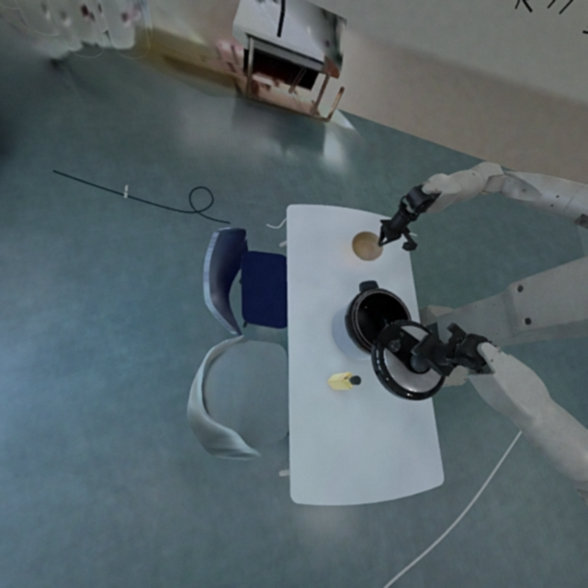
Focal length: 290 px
<question>Please verify whether the lens is less than 0.5 metres from the spot at pixel 341,378. (Y/N)</question>
<answer>N</answer>
<question>At what distance from the camera does the small brown bowl at pixel 364,244 appear (meters)? Number only.</question>
<answer>1.11</answer>
<question>The grey chair at pixel 256,407 — depth (meters)? Number only.</question>
<answer>1.33</answer>
